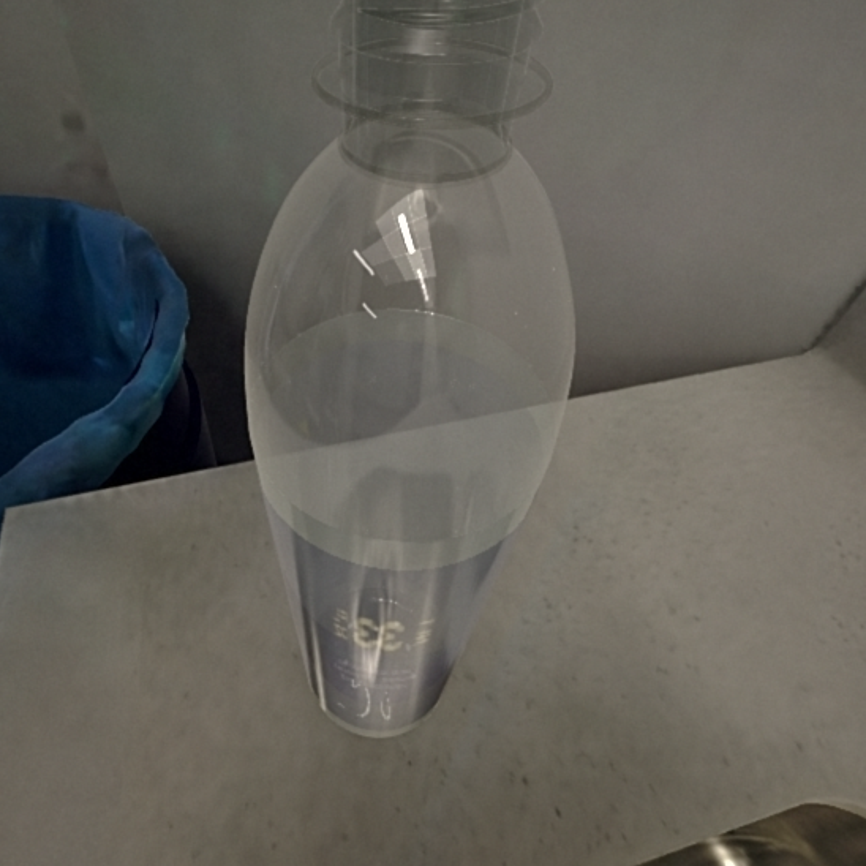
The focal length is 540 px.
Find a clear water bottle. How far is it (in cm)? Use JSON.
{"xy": [443, 234], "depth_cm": 7.5}
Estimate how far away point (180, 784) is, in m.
0.248
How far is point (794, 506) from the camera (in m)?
0.348
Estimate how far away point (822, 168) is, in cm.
37.6
